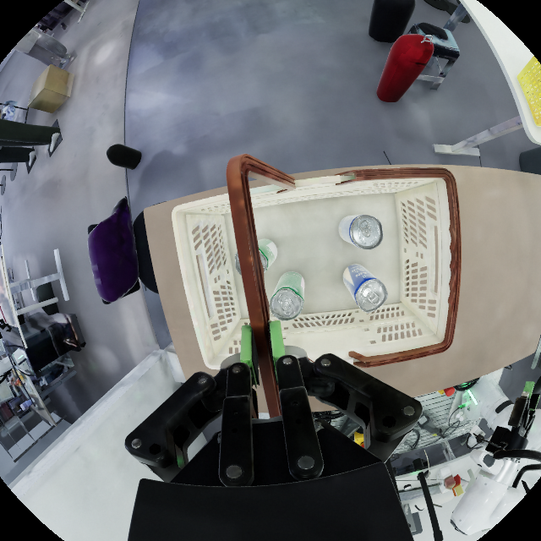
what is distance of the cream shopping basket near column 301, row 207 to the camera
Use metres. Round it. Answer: 0.45 m.
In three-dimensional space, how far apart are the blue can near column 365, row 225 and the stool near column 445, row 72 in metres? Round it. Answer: 1.51 m.
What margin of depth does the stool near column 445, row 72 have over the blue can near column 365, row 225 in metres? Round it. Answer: 0.44 m.
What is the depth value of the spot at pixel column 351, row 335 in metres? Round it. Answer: 0.37 m.
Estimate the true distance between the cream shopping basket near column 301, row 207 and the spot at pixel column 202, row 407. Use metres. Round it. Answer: 0.40 m.
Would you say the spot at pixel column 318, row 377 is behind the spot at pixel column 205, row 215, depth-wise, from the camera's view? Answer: No.
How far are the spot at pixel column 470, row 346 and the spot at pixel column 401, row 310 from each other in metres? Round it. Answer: 0.31 m.
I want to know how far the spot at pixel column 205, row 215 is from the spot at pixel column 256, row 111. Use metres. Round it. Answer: 1.21 m.
